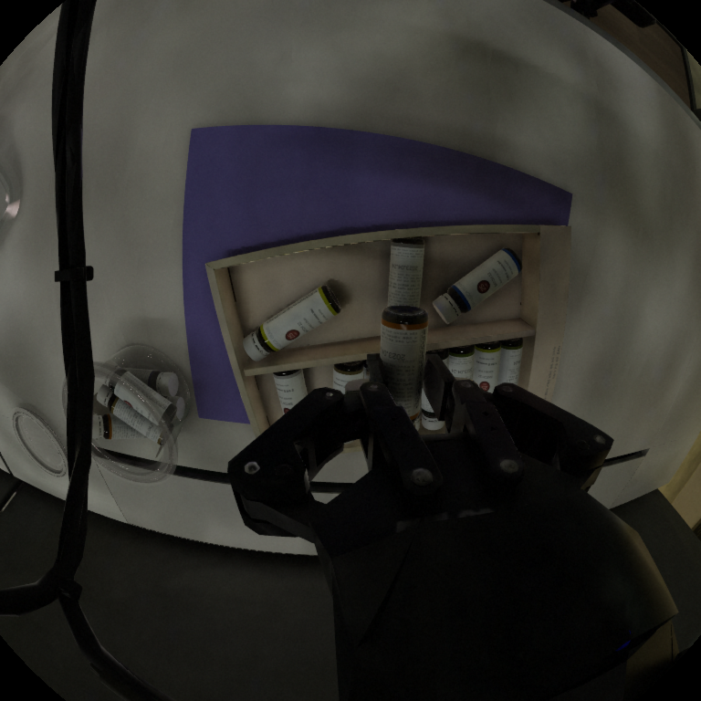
How far apart, point to point, are the round lid at pixel column 35, row 434 and the white vial at pixel column 468, row 298 in cm? Number only.
58.5
How far apart, point to point, are pixel column 343, row 53 and pixel column 249, row 312 in cm? Number only.
22.4
How far apart, point to point, are pixel column 310, row 319 and pixel column 550, row 281 in cm? Number only.
19.5
